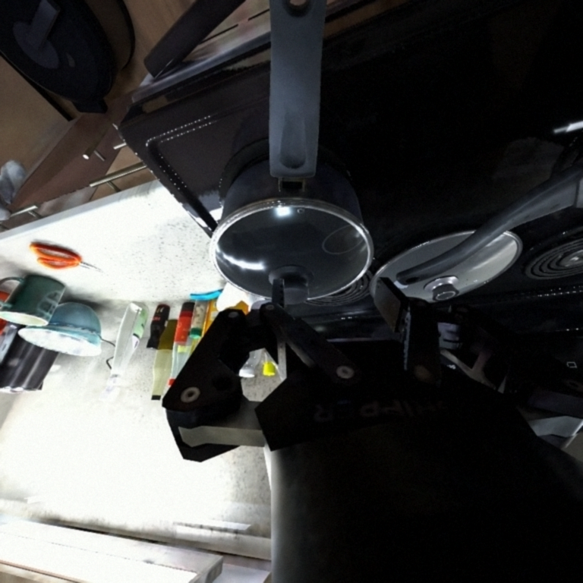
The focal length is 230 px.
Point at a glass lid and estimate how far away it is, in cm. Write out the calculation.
Location: (309, 264)
Edge pixels: (209, 251), (373, 251)
Apparent span = 373 - 209 = 164 px
Real span: about 18.5 cm
Depth = focal length * real span / apparent span = 230 * 18.5 / 164 = 25.9 cm
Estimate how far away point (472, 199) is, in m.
0.325
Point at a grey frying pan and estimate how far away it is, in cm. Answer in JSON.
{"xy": [540, 196], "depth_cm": 23.5}
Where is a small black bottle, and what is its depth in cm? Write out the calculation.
Location: (155, 330)
Edge pixels: (150, 349), (165, 304)
Apparent span = sqrt((165 - 150)^2 + (349 - 304)^2) = 47 px
Real span: about 14.2 cm
Depth = focal length * real span / apparent span = 230 * 14.2 / 47 = 69.5 cm
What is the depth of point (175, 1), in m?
0.756
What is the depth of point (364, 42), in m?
0.183
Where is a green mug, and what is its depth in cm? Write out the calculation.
Location: (33, 311)
Edge pixels: (32, 274), (32, 325)
Apparent span = 325 - 274 = 51 px
Real span: about 13.6 cm
Depth = focal length * real span / apparent span = 230 * 13.6 / 51 = 61.3 cm
